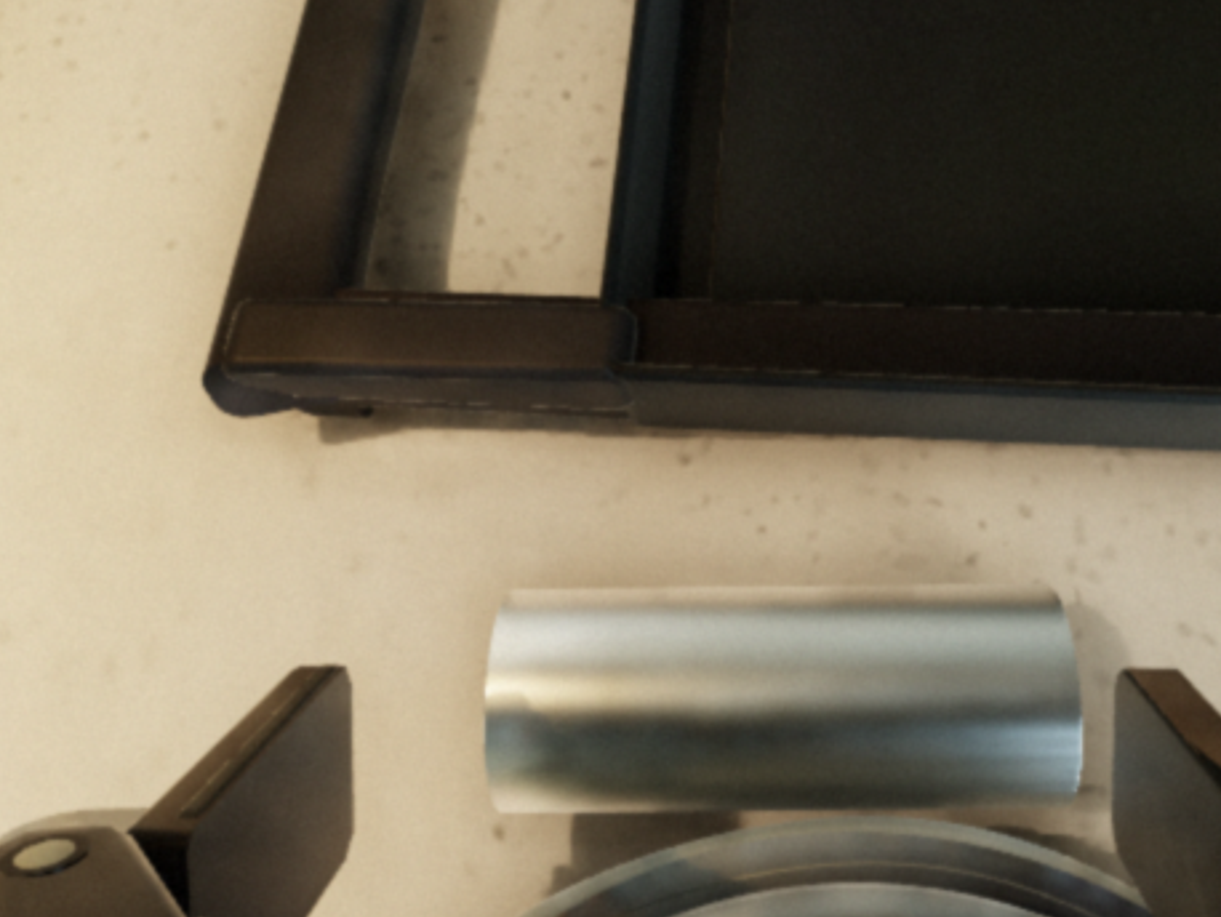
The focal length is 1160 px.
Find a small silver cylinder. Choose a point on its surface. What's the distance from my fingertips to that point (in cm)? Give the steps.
Where the fingertips would meet: pixel (736, 704), depth ≈ 14.4 cm
Small silver cylinder: pixel (782, 689), depth ≈ 15.5 cm
Ahead = object depth − fingertip depth = 15.5 − 14.4 = 1.1 cm
Right of the fingertips ≈ 0.6 cm
Down from the fingertips ≈ 0.2 cm
Distance = √(ahead² + right² + down²) = √(1.1² + 0.6² + 0.2²) = 1.3 cm
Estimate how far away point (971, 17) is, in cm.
21.8
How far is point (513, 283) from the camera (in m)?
0.216
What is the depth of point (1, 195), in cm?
22.6
